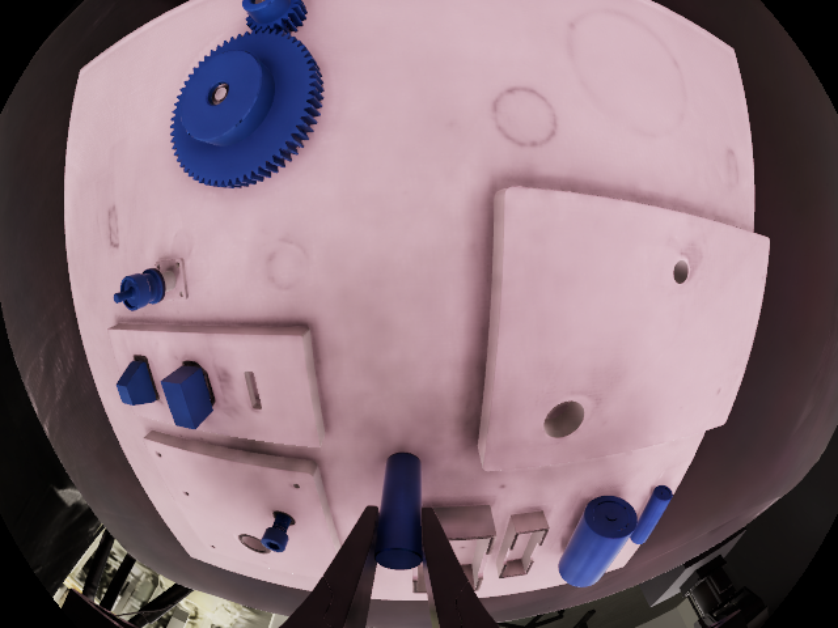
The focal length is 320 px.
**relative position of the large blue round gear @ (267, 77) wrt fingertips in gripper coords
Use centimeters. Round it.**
left by 4; up by 15; forward by 3

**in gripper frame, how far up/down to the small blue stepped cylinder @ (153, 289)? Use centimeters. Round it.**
up by 8

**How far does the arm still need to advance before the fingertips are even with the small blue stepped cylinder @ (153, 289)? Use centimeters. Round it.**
2

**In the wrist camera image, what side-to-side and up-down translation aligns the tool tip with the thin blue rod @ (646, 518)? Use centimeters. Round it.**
right by 15; down by 7

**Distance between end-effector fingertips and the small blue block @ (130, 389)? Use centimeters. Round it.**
13

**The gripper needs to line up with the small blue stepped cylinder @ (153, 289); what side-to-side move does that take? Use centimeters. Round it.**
left by 9

